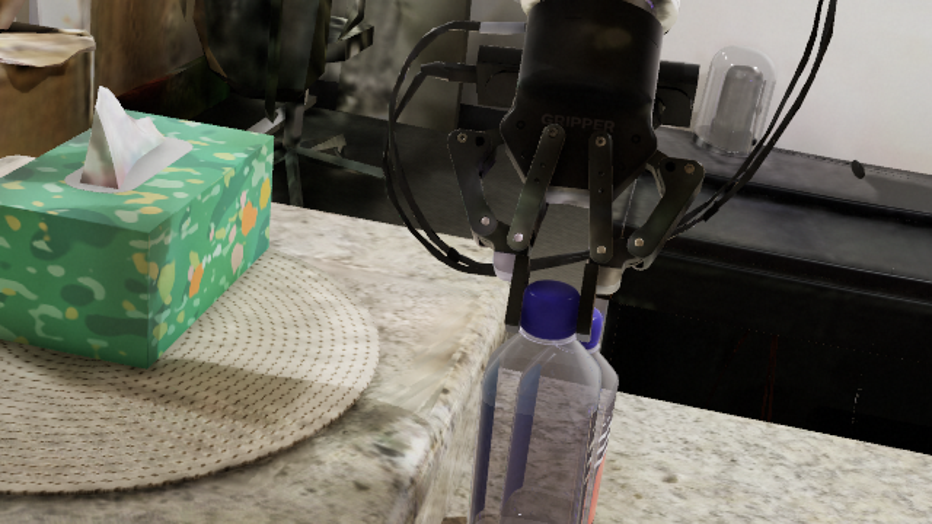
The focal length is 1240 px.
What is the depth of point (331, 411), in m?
0.764
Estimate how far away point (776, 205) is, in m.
1.935
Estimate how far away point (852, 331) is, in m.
1.791
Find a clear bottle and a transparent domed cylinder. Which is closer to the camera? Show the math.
Clear bottle: at (552, 392), depth ≈ 62.4 cm
Transparent domed cylinder: at (724, 121), depth ≈ 203.6 cm
Depths: 62.4 < 203.6
Answer: clear bottle
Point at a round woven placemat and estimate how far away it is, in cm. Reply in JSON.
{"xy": [175, 417], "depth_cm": 73.7}
